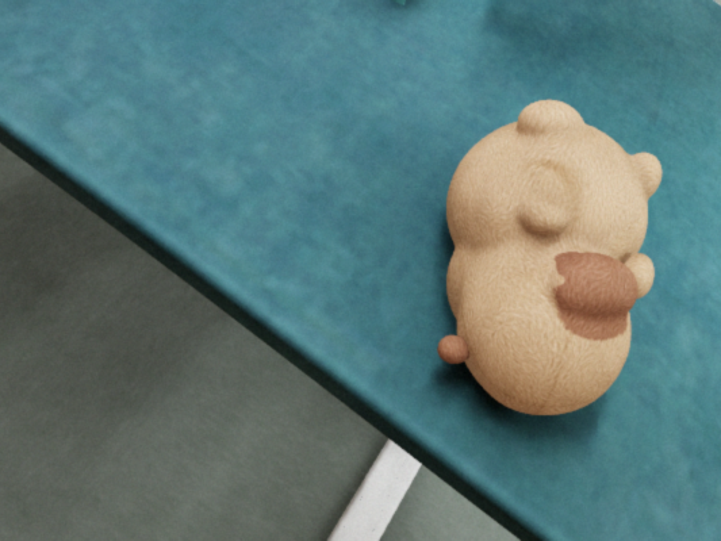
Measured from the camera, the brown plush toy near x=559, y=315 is 425 millimetres away.
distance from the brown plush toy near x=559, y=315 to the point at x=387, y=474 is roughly 845 millimetres
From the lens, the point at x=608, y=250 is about 471 millimetres away.
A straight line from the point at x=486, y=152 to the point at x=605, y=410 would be 208 millimetres long.
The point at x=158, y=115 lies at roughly 529 millimetres from the camera.
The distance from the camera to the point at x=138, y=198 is 490 millimetres.
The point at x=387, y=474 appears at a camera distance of 1205 millimetres.
